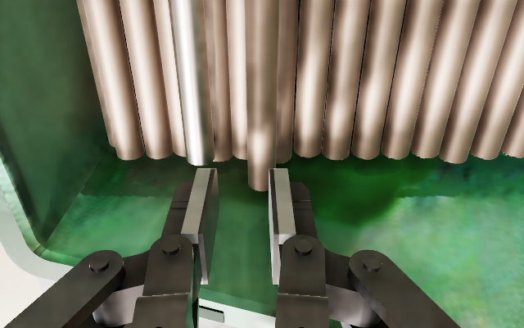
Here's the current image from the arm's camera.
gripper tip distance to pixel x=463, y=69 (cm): 10.4
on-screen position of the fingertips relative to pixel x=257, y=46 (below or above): below
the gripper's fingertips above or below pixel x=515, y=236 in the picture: above
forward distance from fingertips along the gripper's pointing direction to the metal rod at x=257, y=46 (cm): 2.9
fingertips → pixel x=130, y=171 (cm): 8.2
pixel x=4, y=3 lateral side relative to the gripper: left
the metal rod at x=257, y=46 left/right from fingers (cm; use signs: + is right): +0.5
